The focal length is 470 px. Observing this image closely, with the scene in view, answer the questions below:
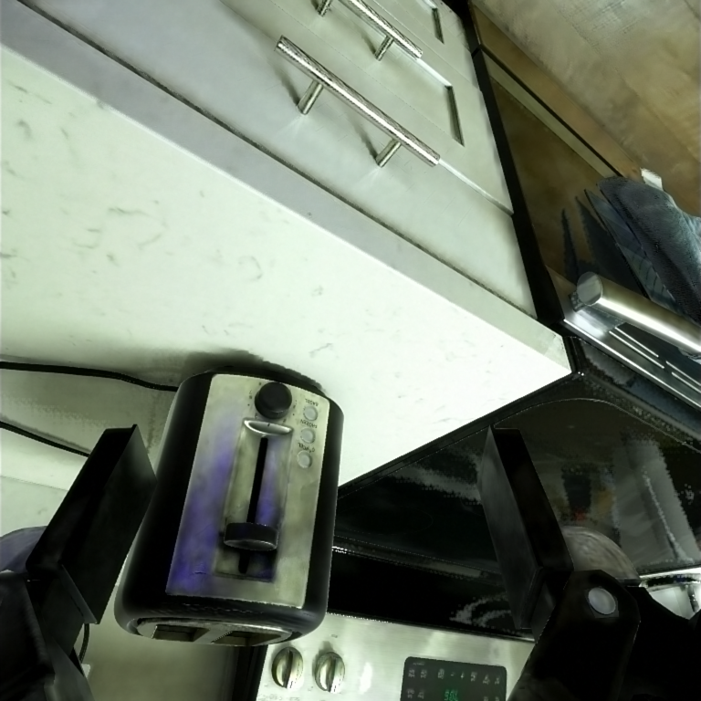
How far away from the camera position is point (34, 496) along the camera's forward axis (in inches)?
26.23

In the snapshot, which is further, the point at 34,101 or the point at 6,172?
the point at 6,172

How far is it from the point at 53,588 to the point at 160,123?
0.234m

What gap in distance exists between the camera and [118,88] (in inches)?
9.48

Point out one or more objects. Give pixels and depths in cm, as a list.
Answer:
- black toaster (210, 533): 31.0 cm
- toaster power cord (47, 369): 41.4 cm

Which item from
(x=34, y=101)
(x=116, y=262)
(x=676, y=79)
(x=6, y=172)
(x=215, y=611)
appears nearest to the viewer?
(x=34, y=101)

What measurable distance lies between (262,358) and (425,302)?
149 mm

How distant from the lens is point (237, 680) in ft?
2.231

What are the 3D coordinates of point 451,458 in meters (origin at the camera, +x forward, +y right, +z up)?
(0.544, 0.117, -0.126)

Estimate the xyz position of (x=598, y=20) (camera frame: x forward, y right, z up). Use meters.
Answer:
(0.964, 0.510, 0.679)

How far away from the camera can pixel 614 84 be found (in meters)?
1.061

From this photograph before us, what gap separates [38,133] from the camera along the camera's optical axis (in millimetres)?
243

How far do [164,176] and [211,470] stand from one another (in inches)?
7.74

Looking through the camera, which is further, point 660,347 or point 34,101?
point 660,347

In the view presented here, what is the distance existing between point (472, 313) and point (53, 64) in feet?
0.925

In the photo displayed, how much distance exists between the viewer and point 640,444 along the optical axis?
0.497m

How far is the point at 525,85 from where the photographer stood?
83.3 cm

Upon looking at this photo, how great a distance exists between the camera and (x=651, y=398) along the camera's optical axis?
1.472ft
